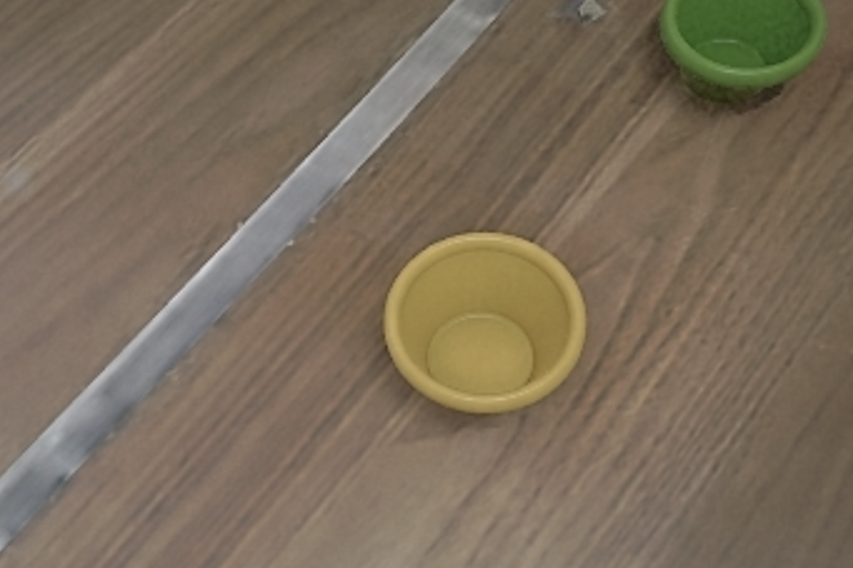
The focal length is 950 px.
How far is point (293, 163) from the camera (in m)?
0.334
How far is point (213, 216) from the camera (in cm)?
32.8
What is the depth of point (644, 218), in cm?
30.9
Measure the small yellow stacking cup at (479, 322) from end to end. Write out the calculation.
True size ~ 5.5 cm
Opposite edges: (383, 322), (584, 322)
Size in pixels = 584 - 383 = 201 px
